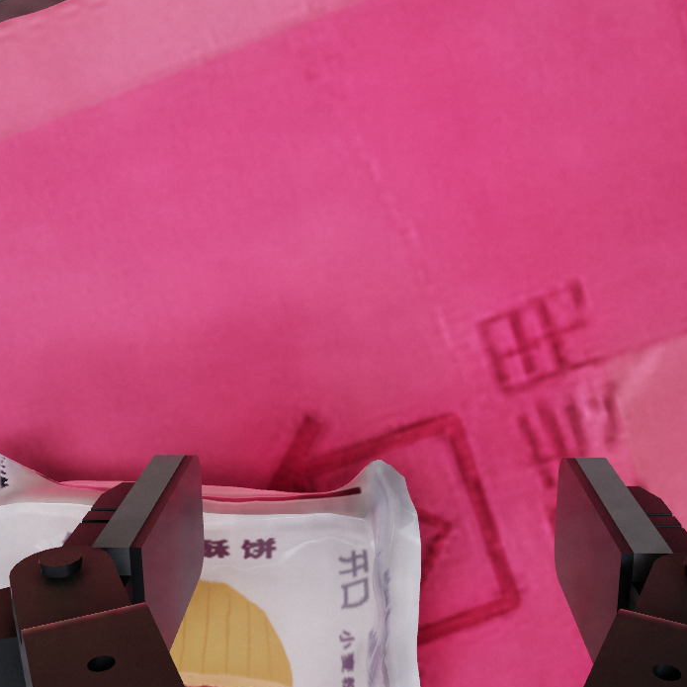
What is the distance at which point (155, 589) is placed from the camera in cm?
12.3

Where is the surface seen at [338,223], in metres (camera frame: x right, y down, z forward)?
(-0.001, -0.027, 0.206)

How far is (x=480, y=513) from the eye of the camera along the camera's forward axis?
21.5cm

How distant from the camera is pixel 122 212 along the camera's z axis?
0.206 metres

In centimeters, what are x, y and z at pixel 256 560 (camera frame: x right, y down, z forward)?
(-1.9, 4.6, 19.1)

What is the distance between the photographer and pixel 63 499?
0.619 feet

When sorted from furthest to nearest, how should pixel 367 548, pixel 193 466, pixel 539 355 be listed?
pixel 539 355 → pixel 367 548 → pixel 193 466

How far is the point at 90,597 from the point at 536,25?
157mm

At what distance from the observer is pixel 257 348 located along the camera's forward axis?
21.0 centimetres

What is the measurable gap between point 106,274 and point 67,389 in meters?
0.029

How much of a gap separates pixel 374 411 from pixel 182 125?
0.079 meters

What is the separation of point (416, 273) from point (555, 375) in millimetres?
41

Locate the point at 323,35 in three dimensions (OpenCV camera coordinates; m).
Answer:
(-0.004, -0.069, 0.200)

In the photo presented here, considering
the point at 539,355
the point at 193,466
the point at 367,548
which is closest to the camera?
the point at 193,466

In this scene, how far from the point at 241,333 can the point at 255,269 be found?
0.050 ft

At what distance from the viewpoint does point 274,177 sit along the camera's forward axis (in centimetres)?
20.4

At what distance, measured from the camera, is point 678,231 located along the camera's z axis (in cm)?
20.5

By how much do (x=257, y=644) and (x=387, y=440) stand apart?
0.180 ft

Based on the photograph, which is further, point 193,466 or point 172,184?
point 172,184

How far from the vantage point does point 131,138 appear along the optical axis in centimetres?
20.3

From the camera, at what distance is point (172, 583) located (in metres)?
0.133

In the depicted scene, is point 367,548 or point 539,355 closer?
point 367,548
